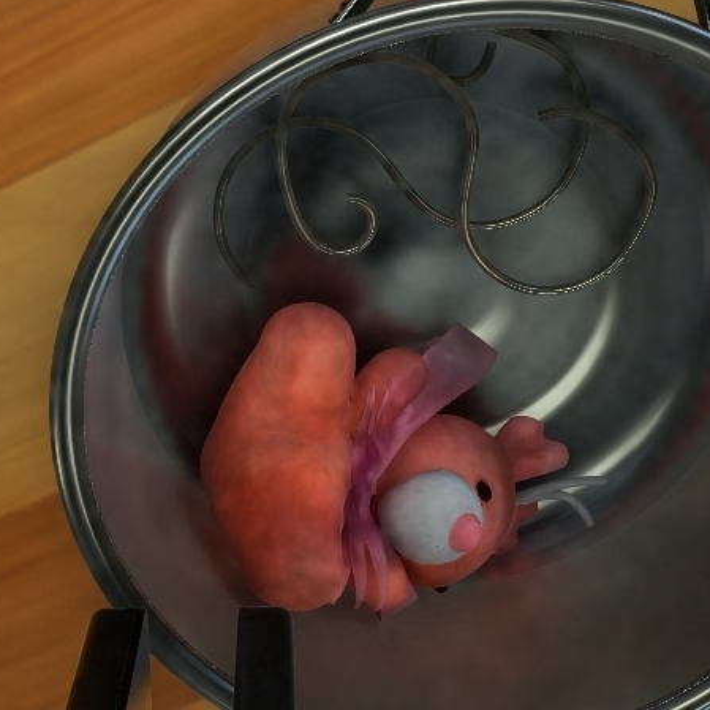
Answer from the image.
Prompt: Looking at this frame, how far are the fingertips from the pink plush bunny toy at pixel (318, 479) in centimetres? Digits only.
Response: 4.4

Prompt: How do I get my jaws over to the curved metal wire at pixel (323, 247)? Need all three directions. Give it in centimetres. Digits only. Count left and up and forward as positive.
Response: (-2.0, 4.0, 6.8)

Prompt: What is the depth gap between the gripper fingertips and pixel (10, 574), along the approach direction only in centimetres? Digits only.
Response: 8.0

Prompt: Check the distance from my fingertips to pixel (312, 226). Give it in centimetres. Digits only.
Response: 8.5

Prompt: Robot self-check: advance 4 cm in gripper direction; still short of pixel (13, 587)? True or false?
Response: True.

Prompt: Is pixel (10, 574) rightward of where the gripper currently is? True or false?
Response: False.

